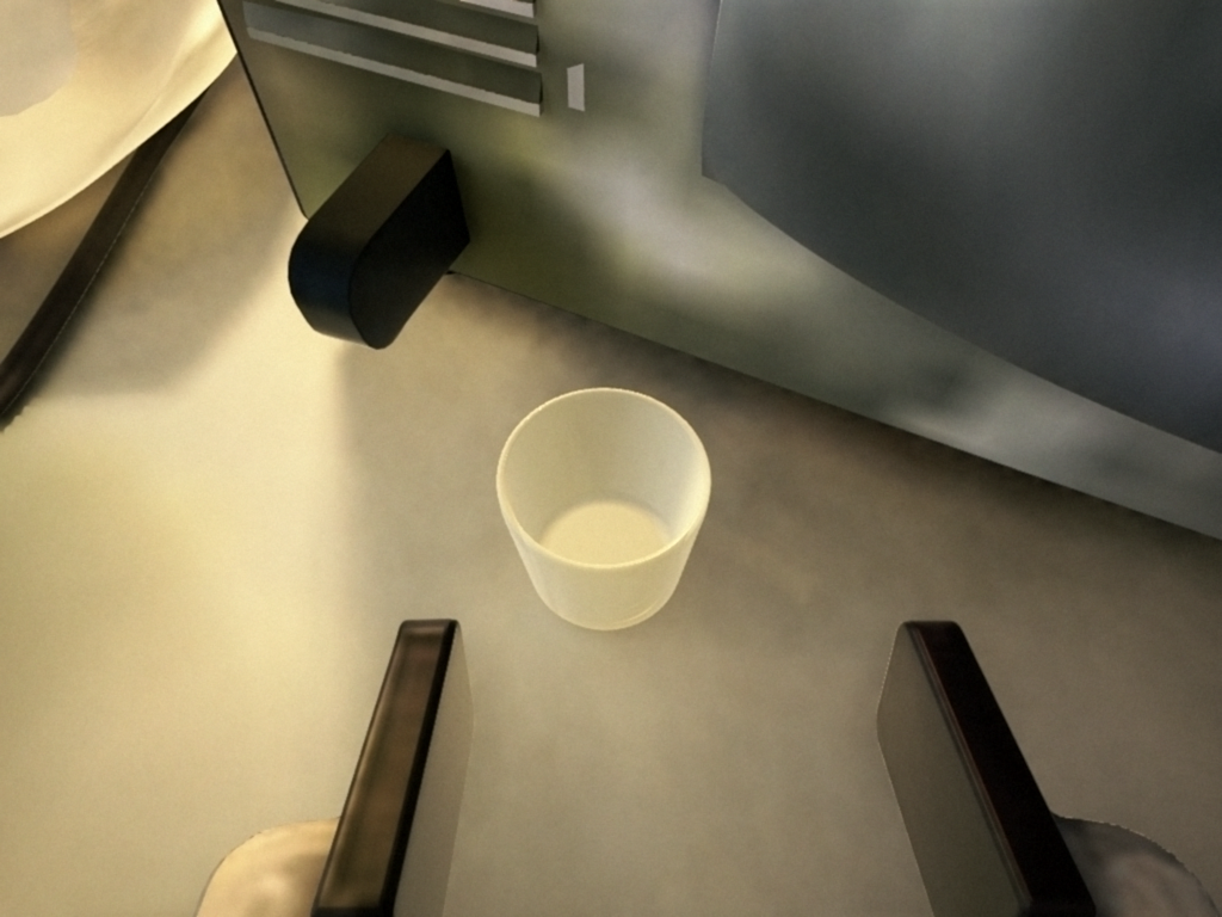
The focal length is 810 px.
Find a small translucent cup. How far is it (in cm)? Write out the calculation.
Position in the image: (623, 552)
Edge pixels: (564, 395), (659, 608)
Size in the image = √((659 − 564)² + (608 − 395)²) = 233 px
Real size ≈ 4.7 cm
Distance from the camera = focal length × real size / size in the image = 810 × 4.7 / 233 = 16.3 cm
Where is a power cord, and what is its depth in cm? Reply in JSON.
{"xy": [86, 265], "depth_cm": 22.2}
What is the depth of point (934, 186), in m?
0.101
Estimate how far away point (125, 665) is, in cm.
16.9
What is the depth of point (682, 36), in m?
0.124
